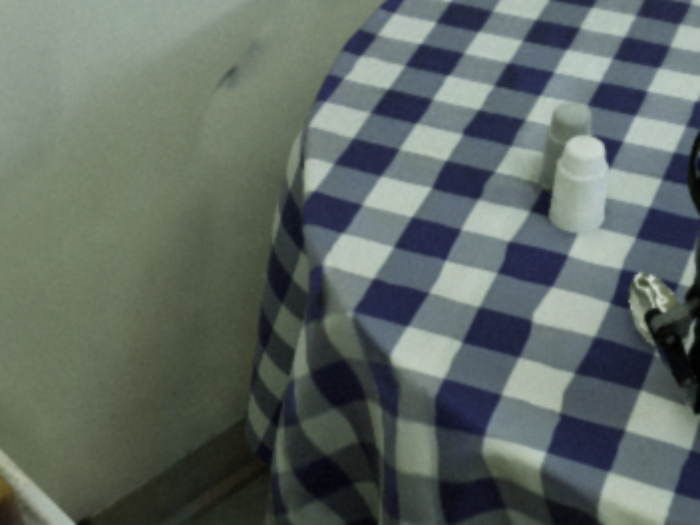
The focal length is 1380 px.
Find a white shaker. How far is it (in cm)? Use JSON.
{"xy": [577, 197], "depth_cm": 107.9}
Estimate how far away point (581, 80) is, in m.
1.258
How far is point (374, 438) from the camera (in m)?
1.120
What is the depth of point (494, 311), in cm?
103.8
